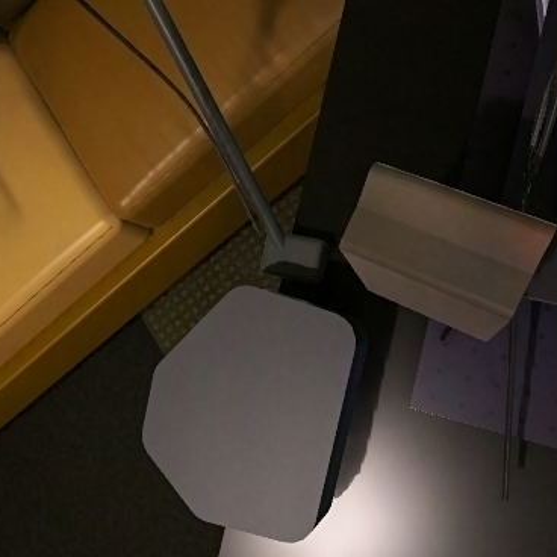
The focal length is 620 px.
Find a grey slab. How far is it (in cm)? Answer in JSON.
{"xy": [245, 401], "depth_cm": 54.5}
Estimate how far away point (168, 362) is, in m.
0.57
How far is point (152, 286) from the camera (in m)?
1.32
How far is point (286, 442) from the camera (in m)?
0.53
